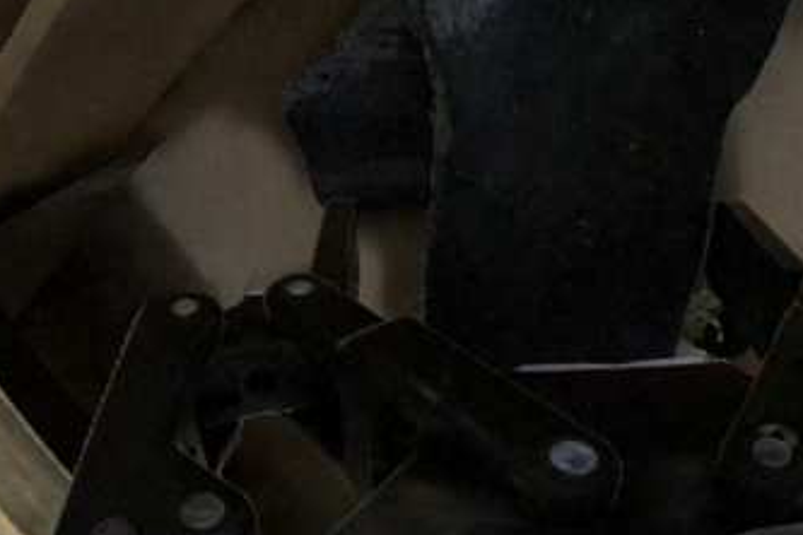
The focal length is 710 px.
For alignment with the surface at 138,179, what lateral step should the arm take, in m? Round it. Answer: 0.14 left
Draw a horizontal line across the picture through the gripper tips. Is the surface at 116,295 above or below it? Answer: below
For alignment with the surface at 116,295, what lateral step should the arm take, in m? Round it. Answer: 0.16 left
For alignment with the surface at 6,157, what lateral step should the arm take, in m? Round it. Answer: 0.14 left
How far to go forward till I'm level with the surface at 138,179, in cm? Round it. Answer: 9
